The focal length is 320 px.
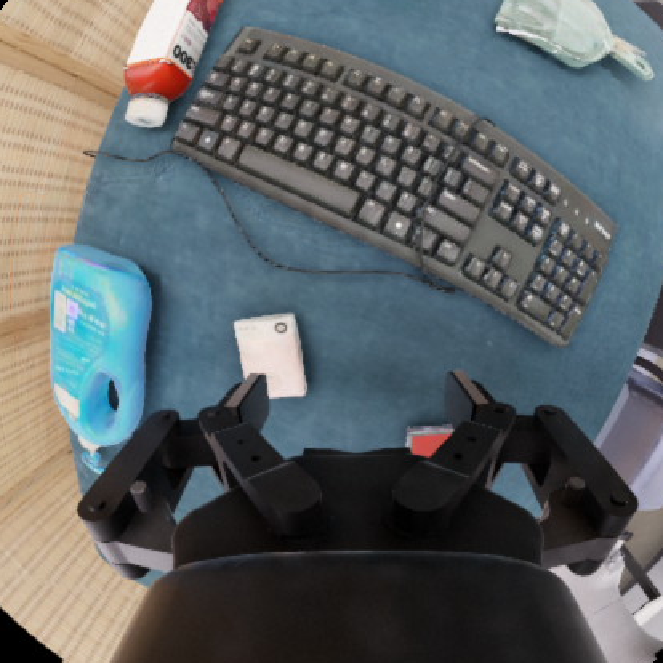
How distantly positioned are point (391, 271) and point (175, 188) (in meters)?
0.223

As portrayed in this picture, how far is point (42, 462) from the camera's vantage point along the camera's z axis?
593mm

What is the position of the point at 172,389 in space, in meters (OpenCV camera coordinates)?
(-0.176, 0.066, 0.320)

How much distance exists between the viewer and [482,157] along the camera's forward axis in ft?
0.729

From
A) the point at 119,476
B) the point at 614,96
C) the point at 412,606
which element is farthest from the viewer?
the point at 614,96

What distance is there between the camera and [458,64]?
0.211m

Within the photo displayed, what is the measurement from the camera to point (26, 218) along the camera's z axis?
0.368 m

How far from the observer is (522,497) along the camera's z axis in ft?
1.089

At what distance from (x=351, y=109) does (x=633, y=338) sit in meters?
0.409

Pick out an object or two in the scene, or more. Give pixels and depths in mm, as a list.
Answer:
- black keyboard [327,164]: 232 mm
- light green dustpan [546,26]: 162 mm
- small rectangular pack [279,337]: 268 mm

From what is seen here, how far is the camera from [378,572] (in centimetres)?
2.5

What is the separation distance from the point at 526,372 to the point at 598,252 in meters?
0.146

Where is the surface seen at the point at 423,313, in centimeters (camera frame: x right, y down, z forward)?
(8.3, -1.6, 27.9)

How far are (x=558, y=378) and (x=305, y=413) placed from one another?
27.6 cm

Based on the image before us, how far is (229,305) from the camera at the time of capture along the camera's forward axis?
0.950ft

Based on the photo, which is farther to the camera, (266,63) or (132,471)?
(266,63)

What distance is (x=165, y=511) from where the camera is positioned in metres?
0.067

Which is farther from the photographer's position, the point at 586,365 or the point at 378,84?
the point at 586,365
